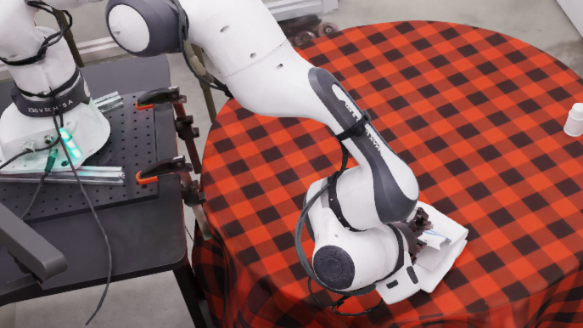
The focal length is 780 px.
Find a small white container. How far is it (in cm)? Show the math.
Location: (576, 125)
Opposite edges: (571, 136), (579, 102)
Span in pixels = sqrt((579 - 571)^2 + (136 - 102)^2) = 35 px
True span: about 7.7 cm
Distance = focal length * true span / span in pixels = 780 * 7.7 / 35 = 171.6 cm
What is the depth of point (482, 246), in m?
1.52
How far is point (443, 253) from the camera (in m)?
1.48
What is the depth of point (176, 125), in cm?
166.9
